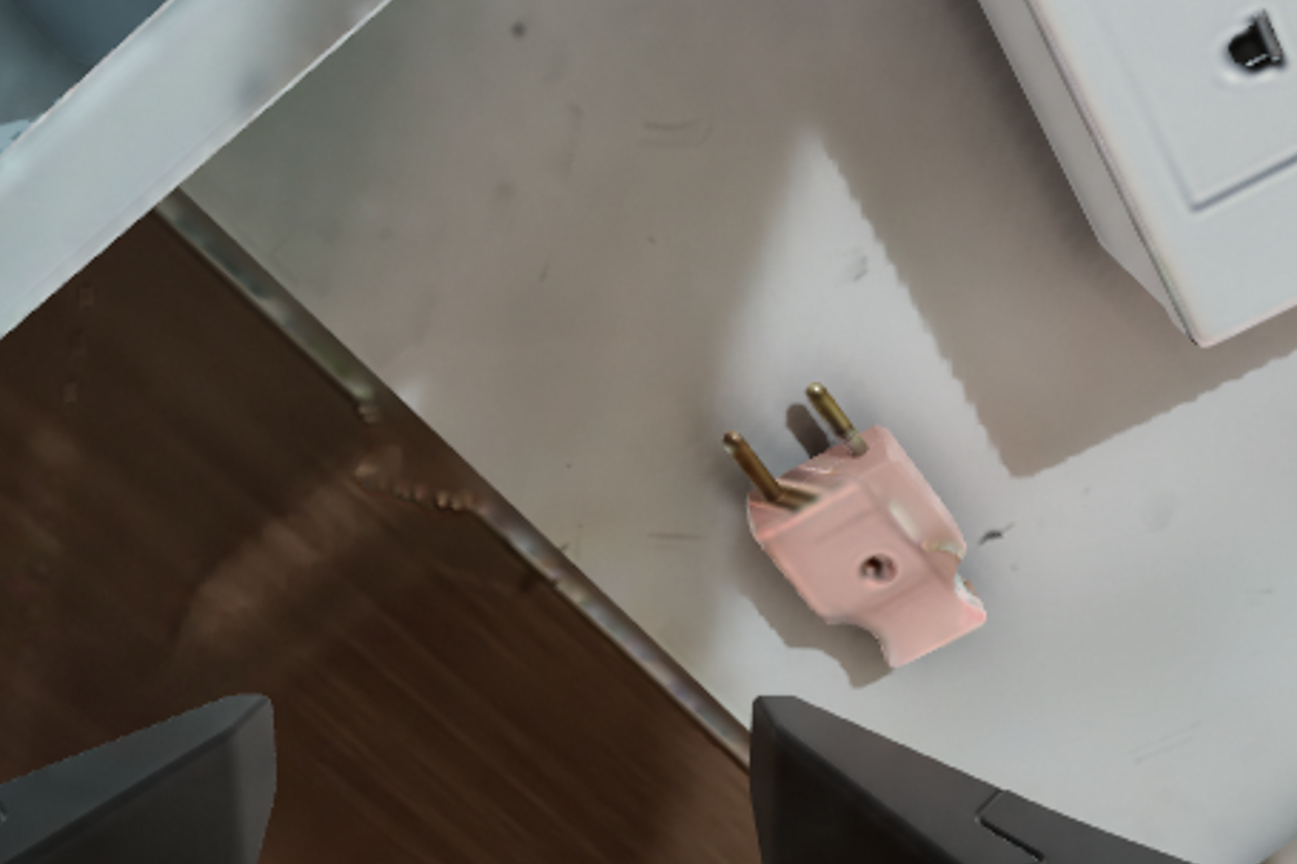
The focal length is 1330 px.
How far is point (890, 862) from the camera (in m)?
0.09
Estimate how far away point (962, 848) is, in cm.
8.2
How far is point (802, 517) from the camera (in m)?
0.25
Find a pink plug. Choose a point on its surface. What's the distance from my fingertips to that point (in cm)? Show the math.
Where the fingertips would meet: at (512, 729), depth ≈ 13.0 cm
Pink plug: at (899, 554), depth ≈ 25.5 cm
Ahead = object depth − fingertip depth = 25.5 − 13.0 = 12.5 cm
Right of the fingertips ≈ 7.0 cm
Down from the fingertips ≈ 0.6 cm
Straight-line distance = √(ahead² + right² + down²) = √(12.5² + 7.0² + 0.6²) = 14.3 cm
